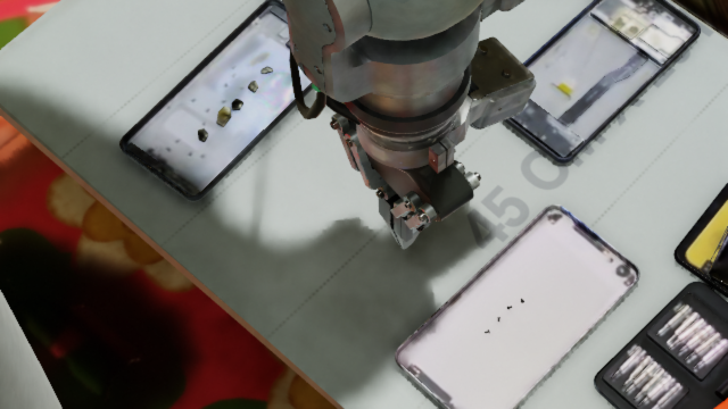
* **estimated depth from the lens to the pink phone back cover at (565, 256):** 96.4 cm
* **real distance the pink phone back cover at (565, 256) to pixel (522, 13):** 19.4 cm
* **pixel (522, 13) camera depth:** 106.0 cm
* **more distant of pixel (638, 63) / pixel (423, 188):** Pixel (638, 63)
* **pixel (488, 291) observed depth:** 95.3 cm
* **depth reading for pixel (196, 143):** 101.1 cm
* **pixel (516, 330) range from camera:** 94.0 cm
